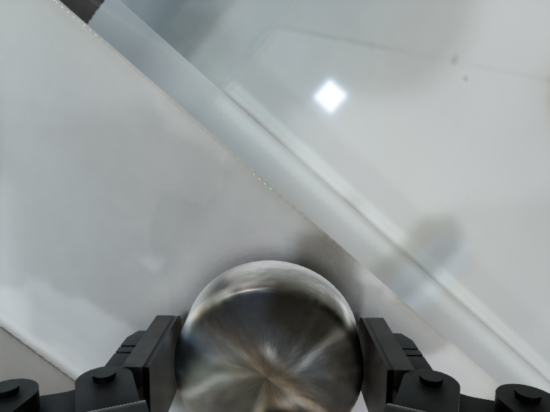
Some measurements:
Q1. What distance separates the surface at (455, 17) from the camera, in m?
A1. Around 0.264 m

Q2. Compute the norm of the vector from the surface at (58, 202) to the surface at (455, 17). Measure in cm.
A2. Around 22.9 cm

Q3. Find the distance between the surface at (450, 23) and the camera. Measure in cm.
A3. Around 26.5 cm

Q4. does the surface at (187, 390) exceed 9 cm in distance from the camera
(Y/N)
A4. Y

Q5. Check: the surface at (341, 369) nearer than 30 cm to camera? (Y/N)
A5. Y

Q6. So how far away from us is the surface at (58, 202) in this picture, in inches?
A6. Around 6.1 in

